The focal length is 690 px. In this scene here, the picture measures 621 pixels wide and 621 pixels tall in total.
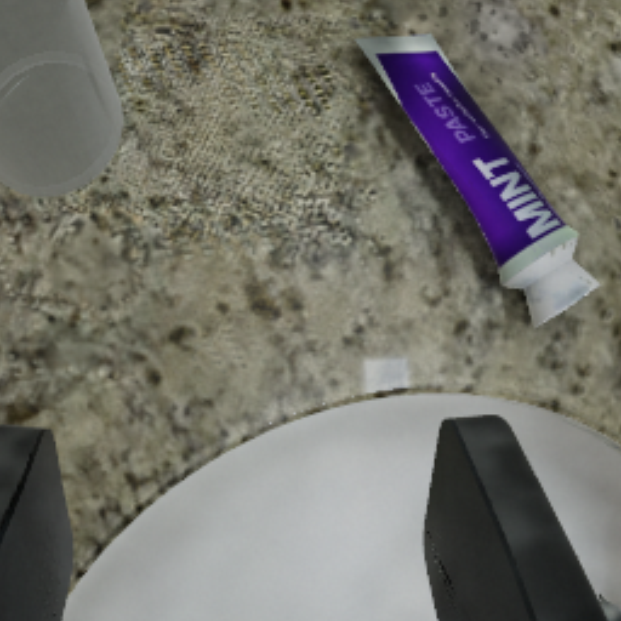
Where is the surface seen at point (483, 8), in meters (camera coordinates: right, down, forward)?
(0.088, -0.144, 0.309)

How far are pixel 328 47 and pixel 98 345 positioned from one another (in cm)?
16.6

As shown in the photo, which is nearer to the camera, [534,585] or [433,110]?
[534,585]

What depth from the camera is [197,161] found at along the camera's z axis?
28.4 centimetres

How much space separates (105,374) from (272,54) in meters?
0.158

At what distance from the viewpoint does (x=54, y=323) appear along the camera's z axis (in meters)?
0.268

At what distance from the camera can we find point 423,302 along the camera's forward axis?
0.284 meters

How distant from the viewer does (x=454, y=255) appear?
0.288 metres

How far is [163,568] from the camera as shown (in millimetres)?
342

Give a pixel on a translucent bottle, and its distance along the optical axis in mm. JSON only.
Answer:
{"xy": [3, 95], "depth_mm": 182}

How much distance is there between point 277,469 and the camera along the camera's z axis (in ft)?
1.173

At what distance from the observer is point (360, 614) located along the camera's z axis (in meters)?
0.402

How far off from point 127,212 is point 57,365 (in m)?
0.070

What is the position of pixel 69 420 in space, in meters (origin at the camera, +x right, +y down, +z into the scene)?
(-0.094, 0.047, 0.263)

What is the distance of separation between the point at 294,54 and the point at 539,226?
0.438 ft

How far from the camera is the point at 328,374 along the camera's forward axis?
27.6cm
